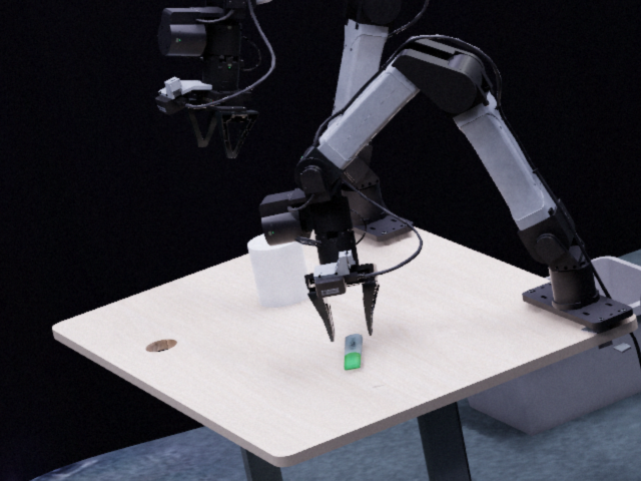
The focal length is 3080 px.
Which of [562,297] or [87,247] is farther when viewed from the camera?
[87,247]

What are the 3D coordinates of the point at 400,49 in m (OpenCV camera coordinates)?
(0.113, -0.270, 4.364)

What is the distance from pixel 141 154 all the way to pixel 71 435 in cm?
56.5

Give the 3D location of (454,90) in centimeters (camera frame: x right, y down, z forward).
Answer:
(18.9, -21.1, 435.1)

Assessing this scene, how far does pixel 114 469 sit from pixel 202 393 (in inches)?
56.58

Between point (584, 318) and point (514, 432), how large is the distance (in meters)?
1.290

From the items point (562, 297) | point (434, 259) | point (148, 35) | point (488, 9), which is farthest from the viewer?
point (488, 9)

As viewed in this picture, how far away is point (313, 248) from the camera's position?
4.977 m

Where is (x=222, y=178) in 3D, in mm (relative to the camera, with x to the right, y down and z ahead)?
(-187, -118, 5893)

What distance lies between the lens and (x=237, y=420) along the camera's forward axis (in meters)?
4.345

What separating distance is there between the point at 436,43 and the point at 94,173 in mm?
1512

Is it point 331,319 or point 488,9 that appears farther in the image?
point 488,9

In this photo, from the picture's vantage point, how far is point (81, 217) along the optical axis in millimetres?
5809

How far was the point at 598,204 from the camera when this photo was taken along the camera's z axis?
638.4 centimetres

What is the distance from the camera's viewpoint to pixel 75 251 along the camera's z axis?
5828 mm

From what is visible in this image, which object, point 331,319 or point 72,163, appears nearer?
point 331,319

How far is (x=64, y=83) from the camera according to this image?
573.5cm

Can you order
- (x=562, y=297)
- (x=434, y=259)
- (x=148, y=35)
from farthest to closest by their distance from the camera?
1. (x=148, y=35)
2. (x=434, y=259)
3. (x=562, y=297)

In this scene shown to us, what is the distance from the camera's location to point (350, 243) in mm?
4485

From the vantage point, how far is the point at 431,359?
4.424 meters

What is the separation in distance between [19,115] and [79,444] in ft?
2.168

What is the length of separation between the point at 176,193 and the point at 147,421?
0.455m

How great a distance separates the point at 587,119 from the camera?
6.324 m
